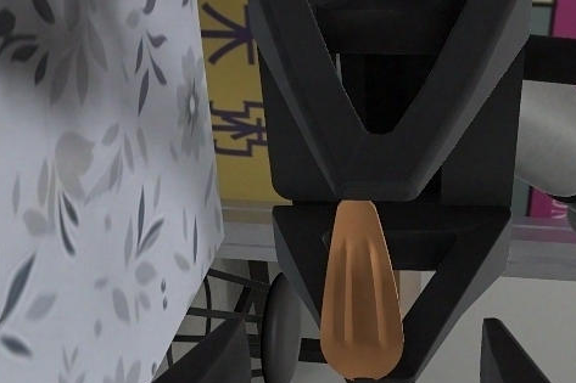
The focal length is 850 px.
Which direction and how far sideways to align the fingertips with pixel (436, 189)?
right by 16 millimetres
What distance is the orange hair clip from the camera at?
a: 175 millimetres
b: 112 millimetres
c: 72 millimetres
d: 46 millimetres
a: 175 millimetres
Pixel (436, 189): still ahead of the fingertips after they advance 200 millimetres in the direction they face?
a: Yes
b: No
b: No
